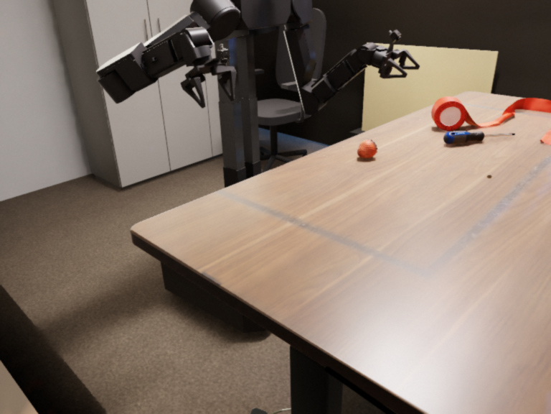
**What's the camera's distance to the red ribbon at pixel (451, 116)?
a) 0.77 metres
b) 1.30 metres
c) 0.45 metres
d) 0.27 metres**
b

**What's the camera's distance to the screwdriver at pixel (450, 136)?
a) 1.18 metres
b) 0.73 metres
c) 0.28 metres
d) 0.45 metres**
a

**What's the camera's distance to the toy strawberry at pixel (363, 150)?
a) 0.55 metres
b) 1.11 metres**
b

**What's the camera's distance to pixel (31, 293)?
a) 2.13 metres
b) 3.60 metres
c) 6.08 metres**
a

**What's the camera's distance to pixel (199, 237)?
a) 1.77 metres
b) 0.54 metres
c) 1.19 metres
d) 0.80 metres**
d

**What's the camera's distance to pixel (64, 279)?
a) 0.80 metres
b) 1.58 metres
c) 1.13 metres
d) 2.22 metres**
d

